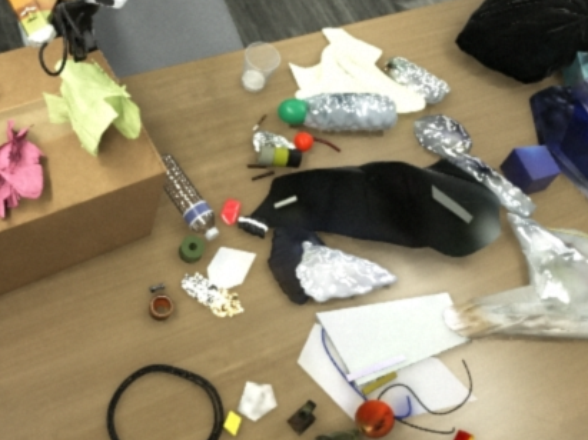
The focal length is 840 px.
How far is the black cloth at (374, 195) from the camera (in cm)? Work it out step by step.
Real span ≈ 52.6 cm
Edges: (272, 180), (498, 215)
Span in pixels = √((498 - 272)² + (215 - 180)²) = 229 px
Depth = focal length · real span / span in pixels = 840 · 52.6 / 229 = 192.9 cm
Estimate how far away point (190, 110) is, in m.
1.97
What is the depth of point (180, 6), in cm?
235.2
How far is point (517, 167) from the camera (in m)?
2.07
